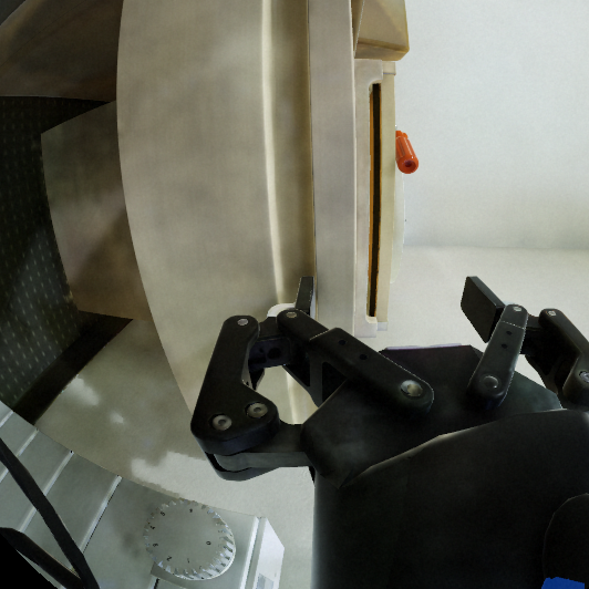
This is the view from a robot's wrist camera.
**to point at the spot at pixel (x=91, y=27) how must the gripper move in left right and up down
Report lengths in centimetres.**
Left: 33 centimetres, up: 27 centimetres

**If the hand keeps moving straight where it points, how far until the fingertips are level with the spot at pixel (x=380, y=314) in centimetres?**
22 centimetres

**How far left/right, up/down and in/out from the fingertips is the spot at pixel (x=119, y=186) in centimetres?**
Left: 37 centimetres, up: 4 centimetres, forward: 22 centimetres

**How much approach distance remains between the fingertips and the spot at pixel (x=91, y=27) in centimetres?**
12 centimetres

**wrist camera vertical offset from the gripper's centerline to the spot at pixel (x=380, y=314)
Report lengths in centimetres.**
Down: 17 centimetres

